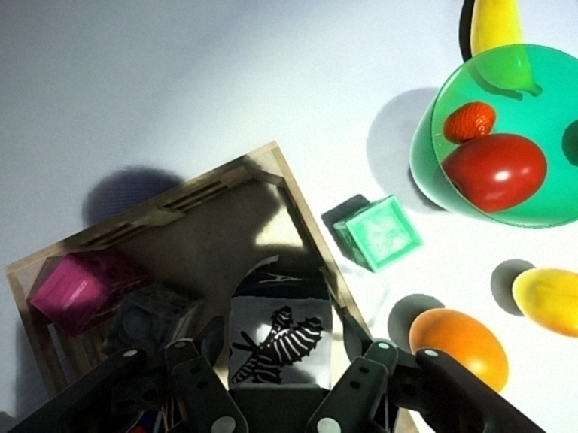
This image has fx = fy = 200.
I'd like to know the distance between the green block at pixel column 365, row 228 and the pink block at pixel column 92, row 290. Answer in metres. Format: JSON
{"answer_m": 0.258}
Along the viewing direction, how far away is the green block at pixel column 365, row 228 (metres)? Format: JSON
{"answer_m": 0.187}
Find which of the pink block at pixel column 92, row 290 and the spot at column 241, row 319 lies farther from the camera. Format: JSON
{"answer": "pink block at pixel column 92, row 290"}
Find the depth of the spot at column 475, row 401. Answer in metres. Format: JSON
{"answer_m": 0.062}
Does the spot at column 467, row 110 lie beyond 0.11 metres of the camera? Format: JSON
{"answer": true}
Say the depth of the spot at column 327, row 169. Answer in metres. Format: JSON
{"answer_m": 0.243}
